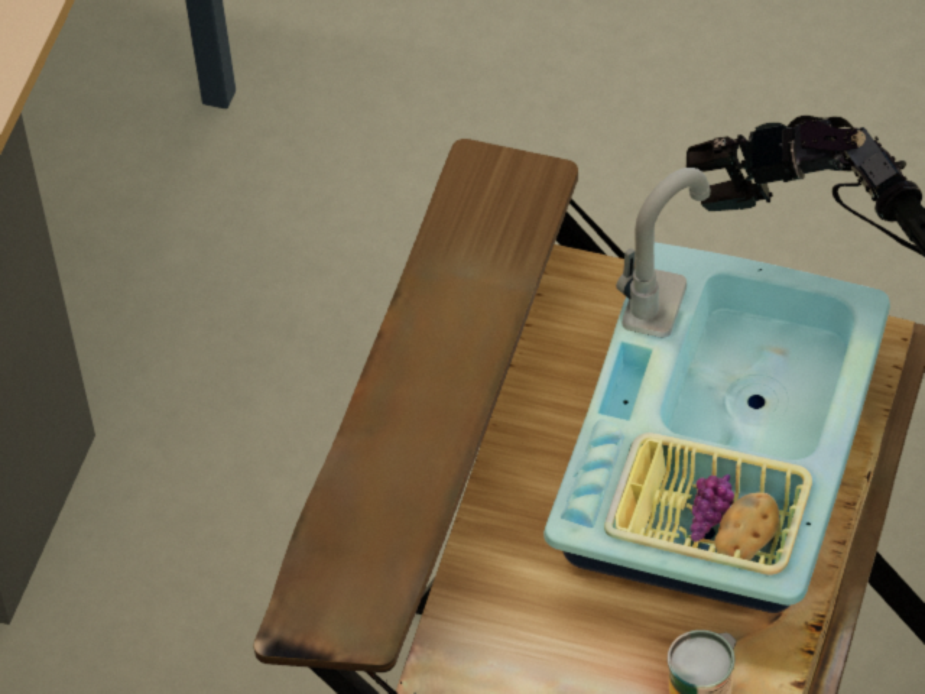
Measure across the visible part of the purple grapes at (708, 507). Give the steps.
Real size ≈ 3.5 cm
Edge pixels: (692, 505), (728, 510)
Apparent size = √((728 − 692)² + (510 − 505)²) = 36 px
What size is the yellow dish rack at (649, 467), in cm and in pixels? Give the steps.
Real size ≈ 18.2 cm
Edge pixels: (618, 481), (800, 524)
Apparent size = √((800 − 618)² + (524 − 481)²) = 187 px
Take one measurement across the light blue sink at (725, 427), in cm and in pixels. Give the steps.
Real size ≈ 26.3 cm
Edge pixels: (595, 388), (846, 464)
Apparent size = √((846 − 595)² + (464 − 388)²) = 262 px
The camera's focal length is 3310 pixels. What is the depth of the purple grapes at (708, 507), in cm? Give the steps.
Distance = focal length × real size ÷ apparent size = 3310 × 3.5 ÷ 36 = 321.8 cm
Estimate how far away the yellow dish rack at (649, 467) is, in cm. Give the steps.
Distance = focal length × real size ÷ apparent size = 3310 × 18.2 ÷ 187 = 322.1 cm
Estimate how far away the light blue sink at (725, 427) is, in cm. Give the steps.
Distance = focal length × real size ÷ apparent size = 3310 × 26.3 ÷ 262 = 332.3 cm
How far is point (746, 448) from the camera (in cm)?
333.4
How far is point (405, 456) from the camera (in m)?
3.261
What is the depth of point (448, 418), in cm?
328.6
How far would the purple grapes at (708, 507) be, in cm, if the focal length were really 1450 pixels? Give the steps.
Distance = focal length × real size ÷ apparent size = 1450 × 3.5 ÷ 36 = 141.0 cm
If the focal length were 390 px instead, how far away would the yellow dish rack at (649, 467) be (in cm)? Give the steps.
Distance = focal length × real size ÷ apparent size = 390 × 18.2 ÷ 187 = 38.0 cm
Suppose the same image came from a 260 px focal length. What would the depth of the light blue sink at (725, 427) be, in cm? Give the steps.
Distance = focal length × real size ÷ apparent size = 260 × 26.3 ÷ 262 = 26.1 cm
